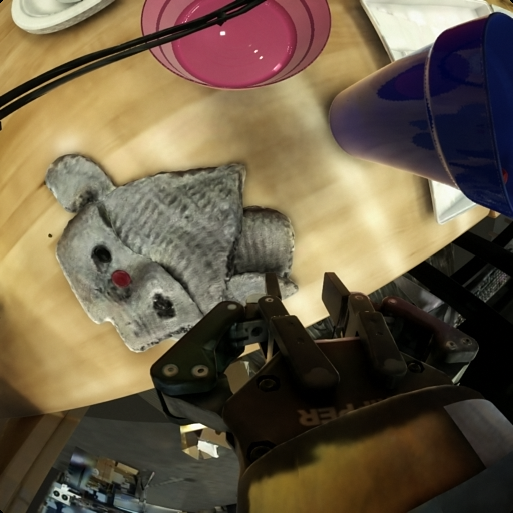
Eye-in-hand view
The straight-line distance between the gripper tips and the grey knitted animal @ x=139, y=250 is 129 millimetres.
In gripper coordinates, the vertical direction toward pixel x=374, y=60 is up.
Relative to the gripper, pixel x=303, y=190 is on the right.
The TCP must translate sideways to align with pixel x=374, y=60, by 76 millimetres right.
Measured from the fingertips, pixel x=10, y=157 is 285 millimetres away.
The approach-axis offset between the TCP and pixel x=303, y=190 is 47 millimetres.
